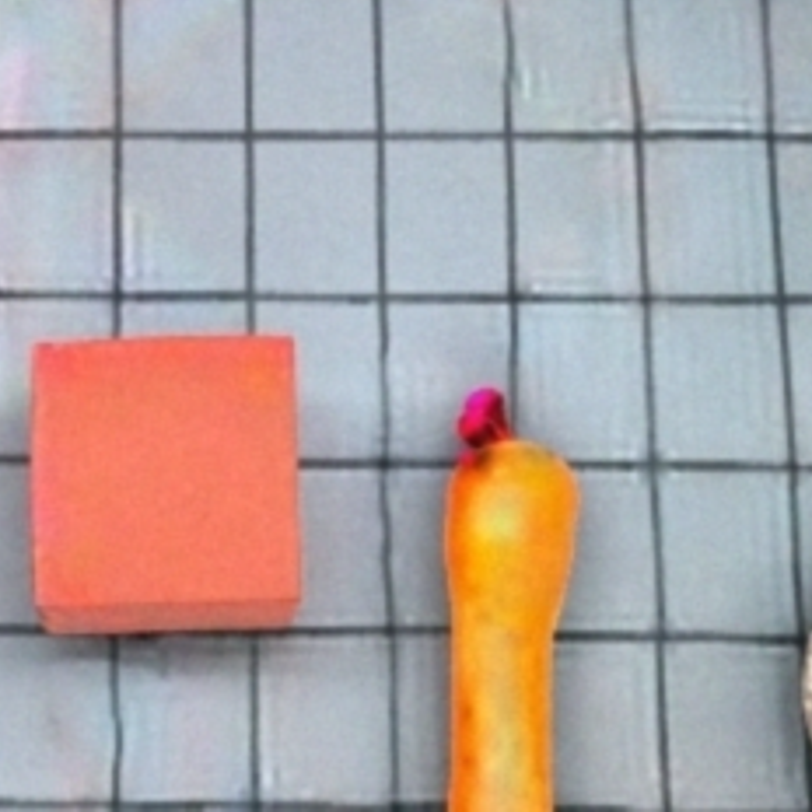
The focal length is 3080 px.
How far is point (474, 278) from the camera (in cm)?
88.2
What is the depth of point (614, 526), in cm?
86.2
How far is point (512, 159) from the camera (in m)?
0.89
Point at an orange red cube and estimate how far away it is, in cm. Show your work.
Position in the image: (215, 470)
Edge pixels: (32, 484), (297, 484)
Span in pixels = 297 - 32 = 265 px
Actual span ~ 6.9 cm
Depth = focal length * actual span / span in pixels = 3080 * 6.9 / 265 = 80.2 cm
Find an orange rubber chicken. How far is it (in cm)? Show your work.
Position in the image: (509, 498)
Edge pixels: (452, 600), (563, 600)
Span in pixels = 563 - 452 = 111 px
Actual span ~ 3.0 cm
Depth = focal length * actual span / span in pixels = 3080 * 3.0 / 111 = 83.2 cm
